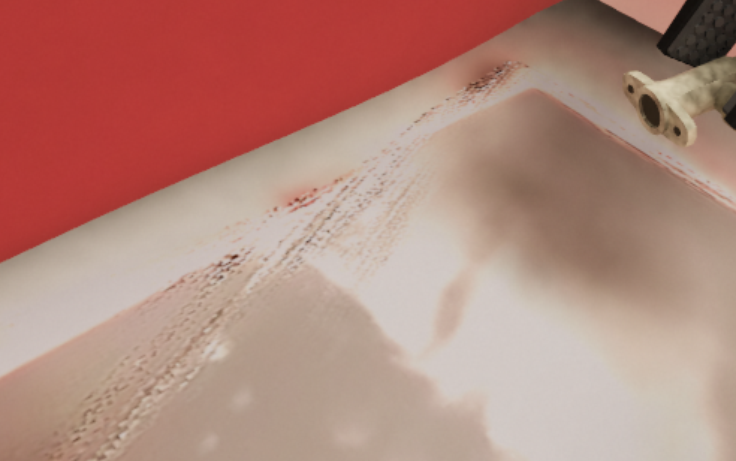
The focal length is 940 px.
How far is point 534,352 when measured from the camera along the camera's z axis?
312mm

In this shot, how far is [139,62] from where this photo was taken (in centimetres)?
33.3

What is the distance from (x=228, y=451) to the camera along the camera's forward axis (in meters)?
0.28

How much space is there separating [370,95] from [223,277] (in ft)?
0.39

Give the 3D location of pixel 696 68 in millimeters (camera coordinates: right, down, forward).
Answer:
(98, -48, 273)

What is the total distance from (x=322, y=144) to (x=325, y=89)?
24 millimetres

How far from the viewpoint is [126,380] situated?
0.30 metres

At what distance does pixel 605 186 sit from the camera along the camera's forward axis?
0.37 meters

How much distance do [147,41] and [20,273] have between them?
93 millimetres

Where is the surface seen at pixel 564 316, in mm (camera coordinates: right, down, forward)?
(69, 30, 324)

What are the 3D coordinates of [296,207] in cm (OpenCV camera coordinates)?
(-2.7, -0.9, 36.3)

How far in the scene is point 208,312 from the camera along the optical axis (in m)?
0.33

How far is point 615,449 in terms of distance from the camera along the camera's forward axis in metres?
0.28

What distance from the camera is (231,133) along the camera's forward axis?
0.38 metres

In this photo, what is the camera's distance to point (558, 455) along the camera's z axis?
0.28 meters

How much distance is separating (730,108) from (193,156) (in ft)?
0.68

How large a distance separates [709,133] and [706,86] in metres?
0.14
